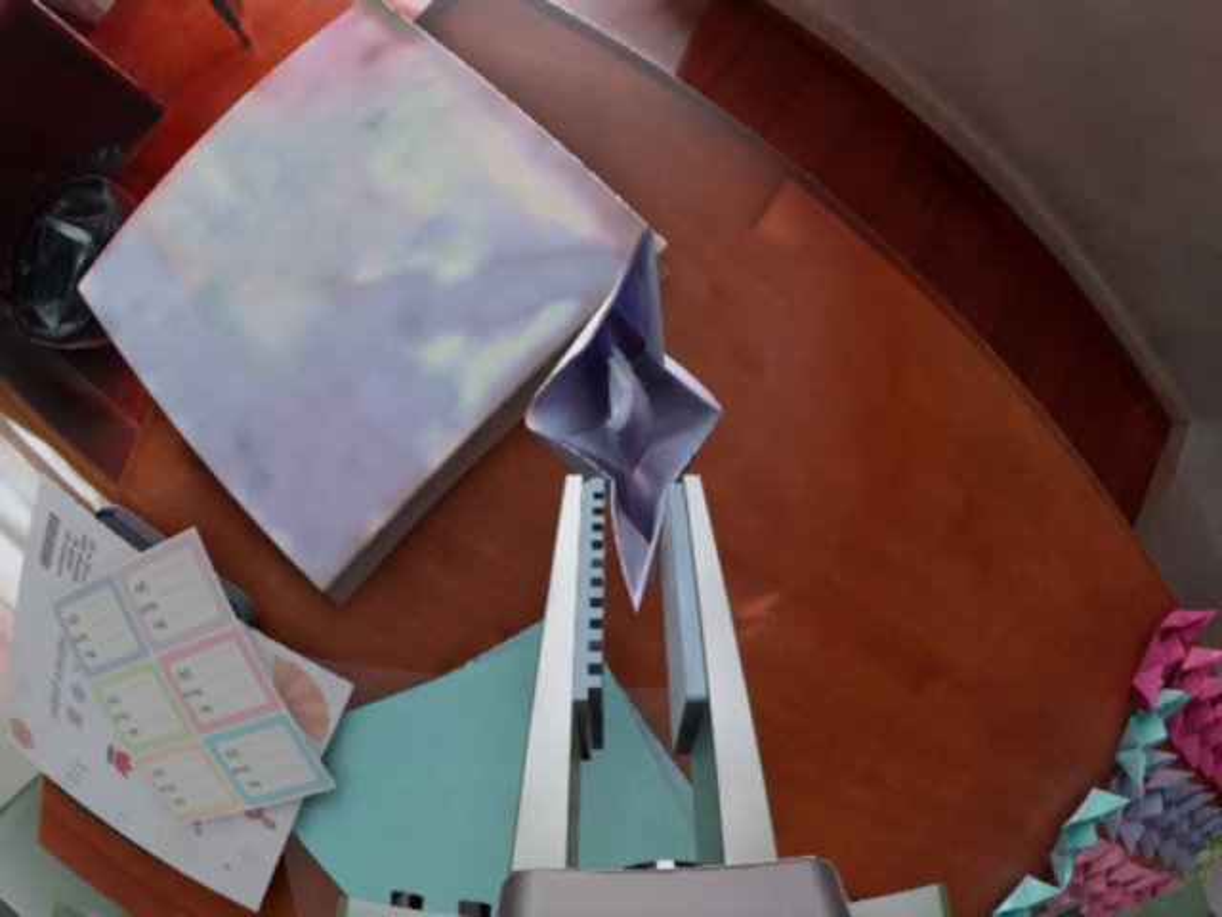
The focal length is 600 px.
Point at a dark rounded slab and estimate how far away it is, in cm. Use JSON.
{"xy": [111, 520], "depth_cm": 16.7}
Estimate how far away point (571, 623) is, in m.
0.089
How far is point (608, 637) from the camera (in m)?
0.207
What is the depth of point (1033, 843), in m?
0.265
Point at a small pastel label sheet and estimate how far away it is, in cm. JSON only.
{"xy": [235, 725], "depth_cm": 17.6}
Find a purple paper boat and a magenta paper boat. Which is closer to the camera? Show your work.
Purple paper boat: at (619, 371), depth ≈ 12.3 cm
Magenta paper boat: at (1144, 686), depth ≈ 24.9 cm
Depths: 12.3 < 24.9
Answer: purple paper boat
